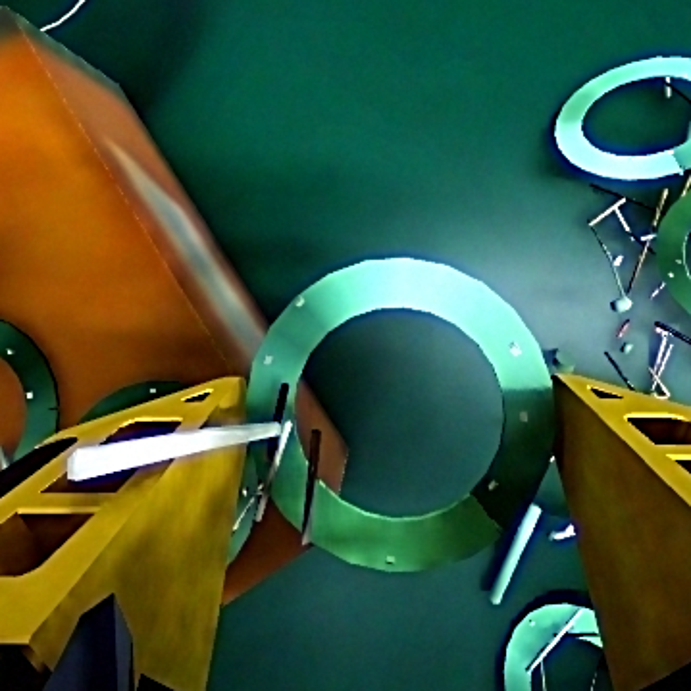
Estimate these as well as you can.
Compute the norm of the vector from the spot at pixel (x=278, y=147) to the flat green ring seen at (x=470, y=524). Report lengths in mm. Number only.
175
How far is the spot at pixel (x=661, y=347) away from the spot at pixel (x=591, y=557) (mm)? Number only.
143
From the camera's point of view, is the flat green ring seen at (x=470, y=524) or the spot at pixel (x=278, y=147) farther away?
spot at pixel (x=278, y=147)
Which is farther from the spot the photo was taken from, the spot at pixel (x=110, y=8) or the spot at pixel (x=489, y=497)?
spot at pixel (x=110, y=8)
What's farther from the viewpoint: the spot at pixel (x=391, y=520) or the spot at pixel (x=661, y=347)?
spot at pixel (x=661, y=347)
